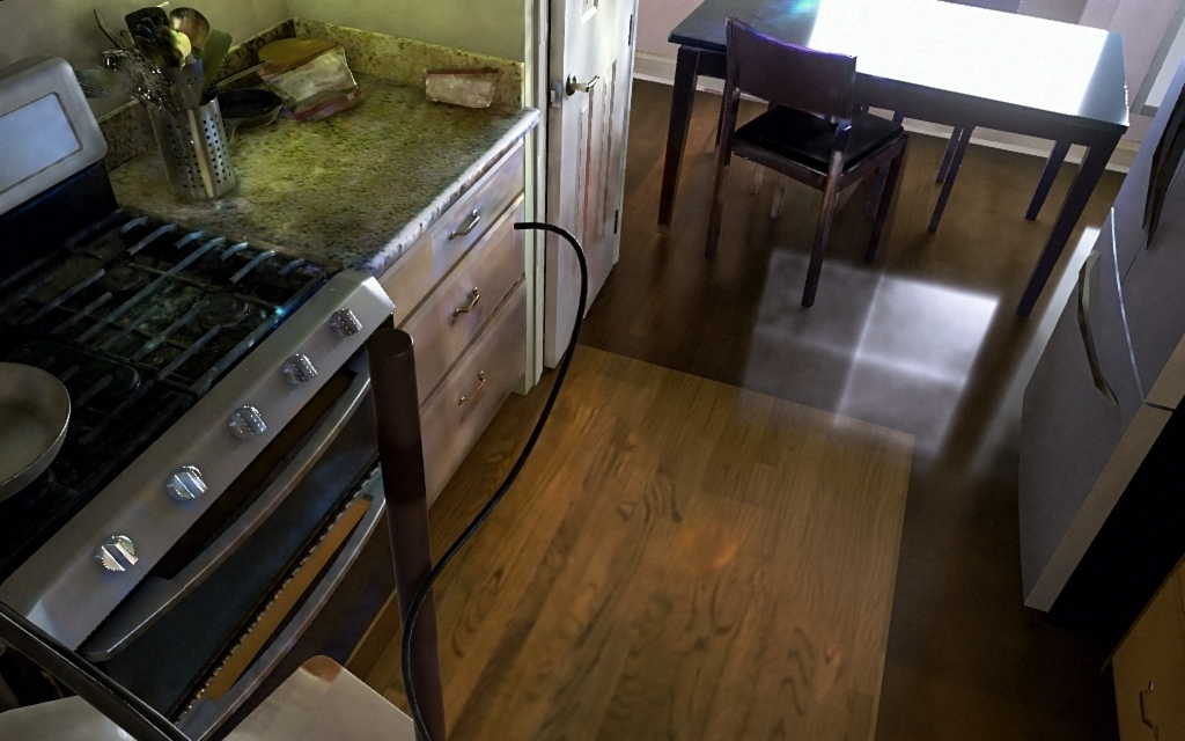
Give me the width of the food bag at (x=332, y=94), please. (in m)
Best guess: 0.17 m.
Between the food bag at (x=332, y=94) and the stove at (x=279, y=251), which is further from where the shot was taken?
The farther one is the food bag.
